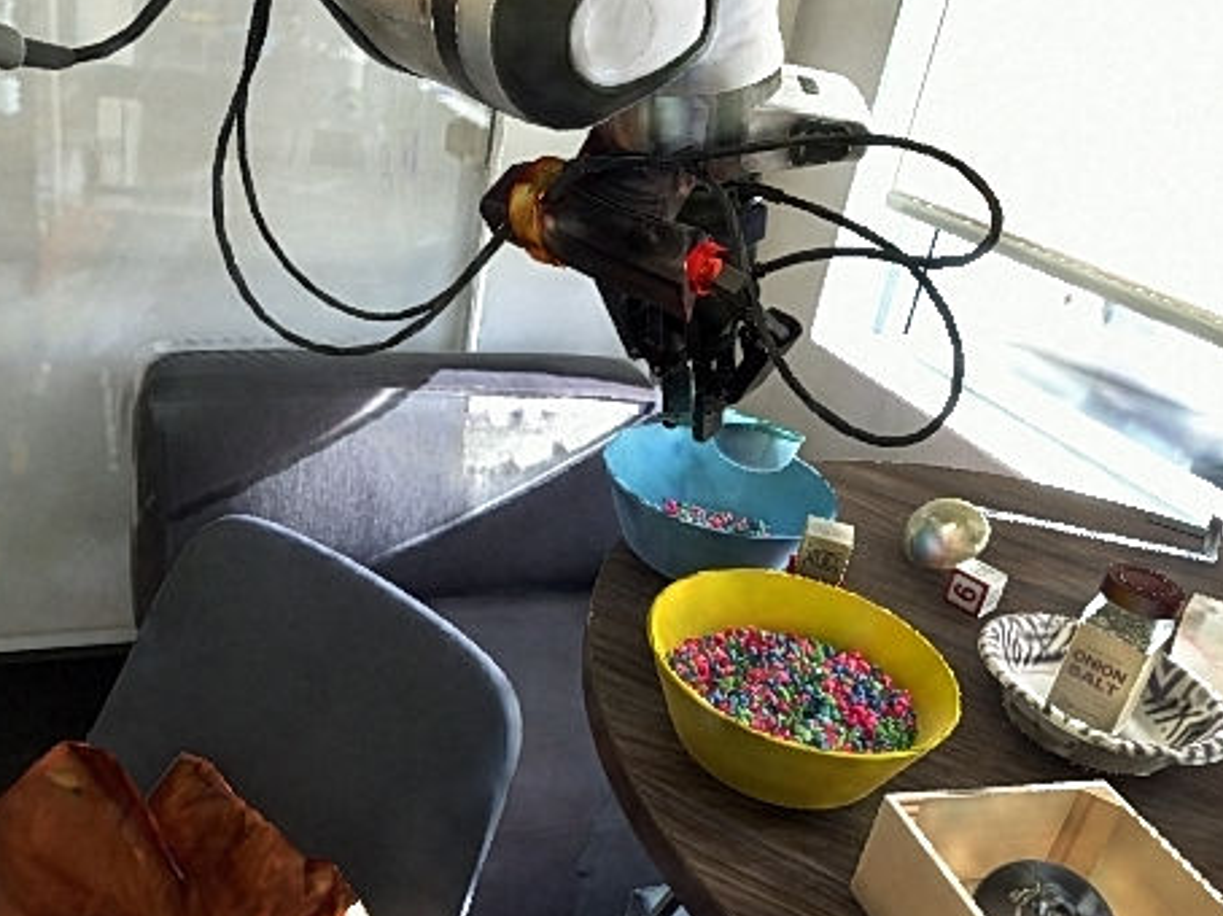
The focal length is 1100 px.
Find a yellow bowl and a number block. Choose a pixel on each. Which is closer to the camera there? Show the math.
Yellow bowl: pixel (884, 639), depth ≈ 67.3 cm
Number block: pixel (984, 583), depth ≈ 80.6 cm
Compare the depths: 67.3 < 80.6
Answer: yellow bowl
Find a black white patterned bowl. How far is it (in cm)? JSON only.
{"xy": [1016, 658], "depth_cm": 74.1}
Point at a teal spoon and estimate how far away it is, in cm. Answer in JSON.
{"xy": [755, 451], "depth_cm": 73.0}
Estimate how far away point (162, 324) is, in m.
1.985
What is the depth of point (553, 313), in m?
2.233
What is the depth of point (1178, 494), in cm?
158.2
